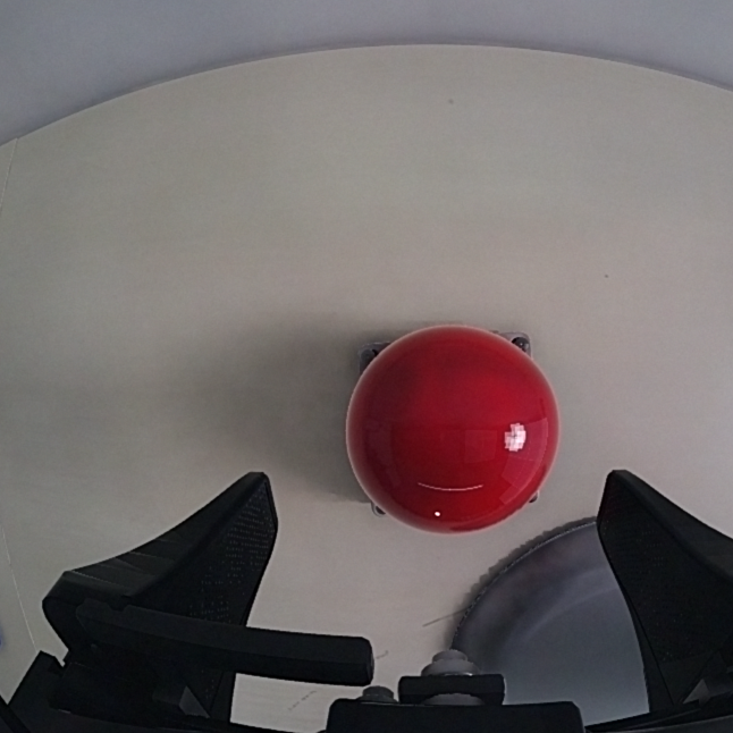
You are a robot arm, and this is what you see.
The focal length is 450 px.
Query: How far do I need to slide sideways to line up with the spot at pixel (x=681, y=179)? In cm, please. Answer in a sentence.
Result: Relative to the jaws, the side-to-side position of the spot at pixel (x=681, y=179) is 15.0 centimetres to the right.
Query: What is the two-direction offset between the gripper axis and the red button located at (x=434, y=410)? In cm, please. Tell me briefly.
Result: You'd move 0.1 centimetres to the left and 1.1 centimetres up.
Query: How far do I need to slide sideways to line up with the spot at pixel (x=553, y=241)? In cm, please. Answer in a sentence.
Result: Relative to the jaws, the side-to-side position of the spot at pixel (x=553, y=241) is 6.4 centimetres to the right.
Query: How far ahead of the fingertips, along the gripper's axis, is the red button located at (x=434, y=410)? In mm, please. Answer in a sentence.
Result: In the pointing direction, the distance still to close between the jaws and the red button located at (x=434, y=410) is 37 millimetres.
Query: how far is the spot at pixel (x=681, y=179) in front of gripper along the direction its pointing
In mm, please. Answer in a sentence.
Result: Along the gripper's pointing direction, the spot at pixel (x=681, y=179) lies ahead of the fingertips by 151 millimetres.
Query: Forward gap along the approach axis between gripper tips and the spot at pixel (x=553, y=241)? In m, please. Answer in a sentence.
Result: Counting only the direction the gripper points, the spot at pixel (x=553, y=241) is ahead of the jaw tips by 0.136 metres.
